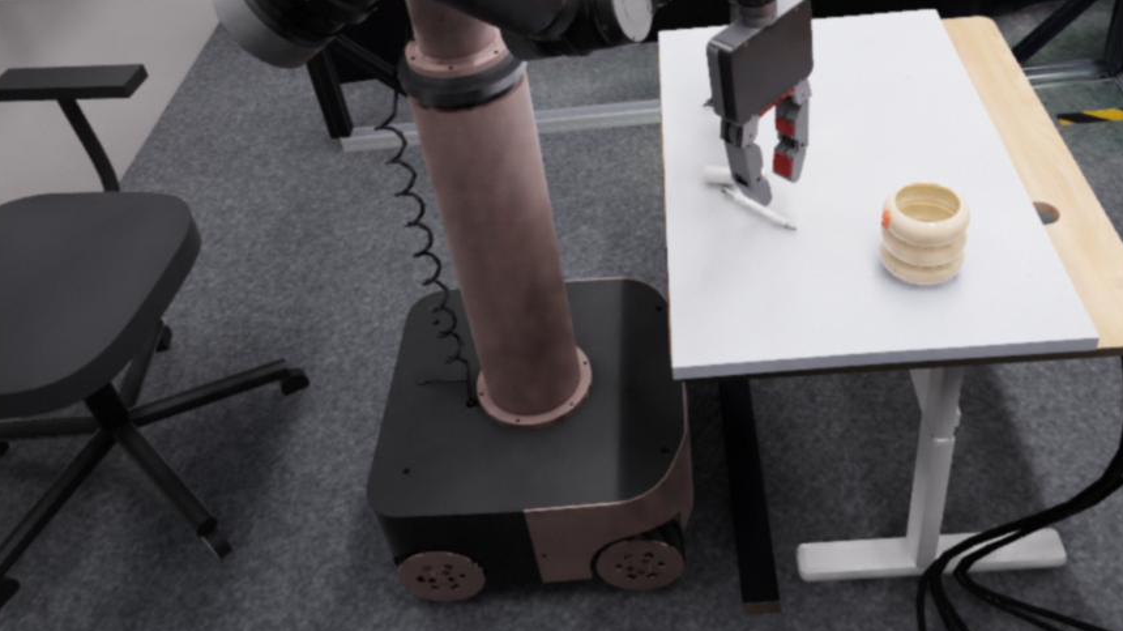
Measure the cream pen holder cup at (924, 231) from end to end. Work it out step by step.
Physical size ≈ 13.1 cm
Edge pixels: (922, 284), (927, 181)
Apparent size = √((927 − 922)² + (284 − 181)²) = 103 px
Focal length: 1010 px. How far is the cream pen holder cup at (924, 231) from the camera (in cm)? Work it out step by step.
Depth = focal length × physical size ÷ apparent size = 1010 × 13.1 ÷ 103 = 128.5 cm
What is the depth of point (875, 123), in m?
1.54
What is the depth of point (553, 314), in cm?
151.1
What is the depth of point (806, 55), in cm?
125.4
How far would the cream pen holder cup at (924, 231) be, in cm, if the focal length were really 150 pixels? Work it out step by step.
Depth = focal length × physical size ÷ apparent size = 150 × 13.1 ÷ 103 = 19.1 cm
